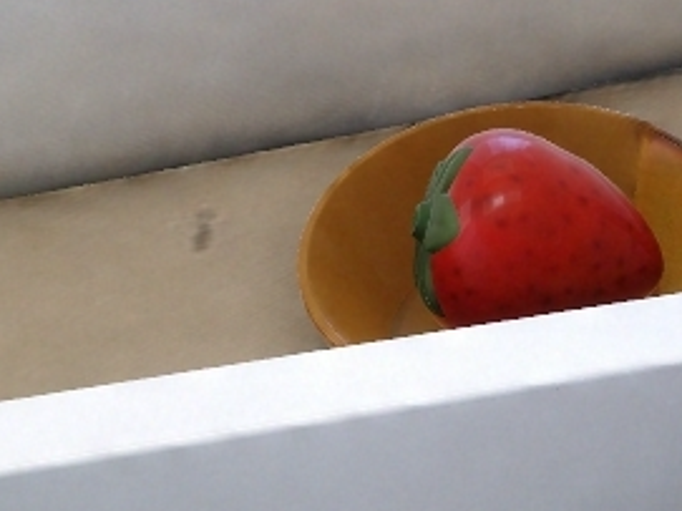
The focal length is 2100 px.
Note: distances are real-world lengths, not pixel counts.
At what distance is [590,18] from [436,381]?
0.18 meters

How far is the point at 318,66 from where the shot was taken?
1.441 feet

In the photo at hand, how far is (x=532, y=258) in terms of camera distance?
0.36m

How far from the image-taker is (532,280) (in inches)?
14.33

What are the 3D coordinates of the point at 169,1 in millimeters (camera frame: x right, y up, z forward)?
(-34, 51, 424)

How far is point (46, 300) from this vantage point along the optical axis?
0.42 metres

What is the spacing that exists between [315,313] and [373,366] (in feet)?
0.28

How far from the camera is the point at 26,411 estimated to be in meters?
0.28

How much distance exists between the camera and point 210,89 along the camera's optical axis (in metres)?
0.44

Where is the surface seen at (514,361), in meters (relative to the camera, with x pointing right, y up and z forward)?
(0.023, -0.014, 0.280)

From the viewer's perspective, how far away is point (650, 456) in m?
0.29

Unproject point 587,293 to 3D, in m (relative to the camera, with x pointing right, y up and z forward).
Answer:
(0.044, -0.007, 0.369)

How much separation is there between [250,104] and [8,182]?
5.4cm

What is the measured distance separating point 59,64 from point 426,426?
0.18m

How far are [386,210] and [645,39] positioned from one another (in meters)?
0.08

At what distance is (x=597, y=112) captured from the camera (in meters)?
0.40

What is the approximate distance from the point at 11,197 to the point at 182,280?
54 mm

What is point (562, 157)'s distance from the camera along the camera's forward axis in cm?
37.5
